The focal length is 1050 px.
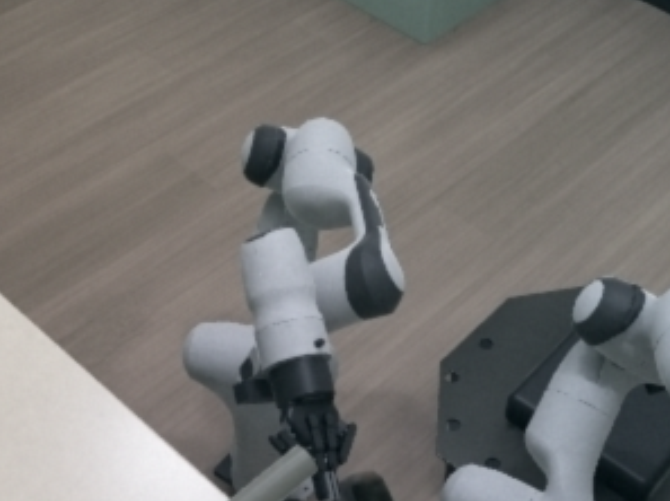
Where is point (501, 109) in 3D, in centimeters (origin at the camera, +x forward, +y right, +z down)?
(274.7, 43.5, -36.4)

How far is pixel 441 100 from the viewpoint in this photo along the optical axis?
2.771 metres

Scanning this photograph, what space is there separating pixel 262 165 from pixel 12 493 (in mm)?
880

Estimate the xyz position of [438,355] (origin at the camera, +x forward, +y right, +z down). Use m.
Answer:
(2.169, 0.216, 0.218)

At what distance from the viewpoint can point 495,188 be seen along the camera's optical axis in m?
2.533

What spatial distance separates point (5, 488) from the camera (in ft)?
2.880

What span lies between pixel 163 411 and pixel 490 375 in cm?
64.4

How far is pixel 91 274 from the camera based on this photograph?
232.5cm

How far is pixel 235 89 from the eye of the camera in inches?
109.98

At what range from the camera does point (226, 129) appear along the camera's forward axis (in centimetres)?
267.7

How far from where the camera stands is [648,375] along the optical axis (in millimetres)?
1460

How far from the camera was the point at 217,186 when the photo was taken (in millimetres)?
2529

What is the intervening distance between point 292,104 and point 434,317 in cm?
79.1

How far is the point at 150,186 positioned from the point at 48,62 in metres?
0.581

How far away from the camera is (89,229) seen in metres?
2.423

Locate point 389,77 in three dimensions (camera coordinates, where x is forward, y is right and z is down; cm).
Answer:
(283.6, 14.6, -45.7)

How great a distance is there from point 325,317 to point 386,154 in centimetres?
131.1
